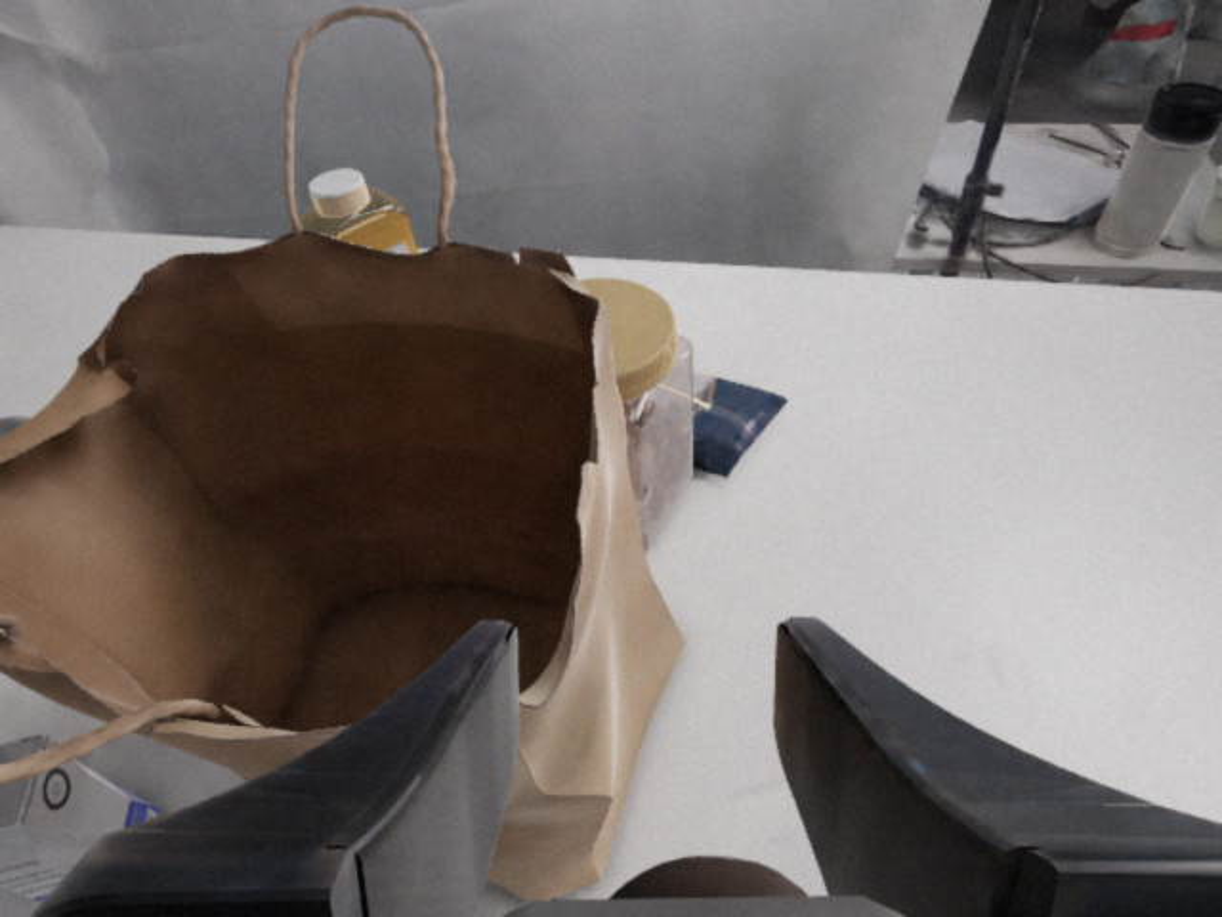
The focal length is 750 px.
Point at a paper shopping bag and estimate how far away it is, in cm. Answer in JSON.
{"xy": [403, 400], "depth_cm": 38.1}
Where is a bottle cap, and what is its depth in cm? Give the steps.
Position in the image: (344, 203)
Endpoints: (313, 201), (366, 184)
Apparent size = sqrt((366 - 313)**2 + (201 - 184)**2) = 56 px
True size ~ 4.1 cm
Distance from the camera = focal length * true size / apparent size = 750 * 4.1 / 56 = 54.9 cm
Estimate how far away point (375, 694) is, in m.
0.448
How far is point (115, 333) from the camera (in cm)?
31.1
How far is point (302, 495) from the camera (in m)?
0.416
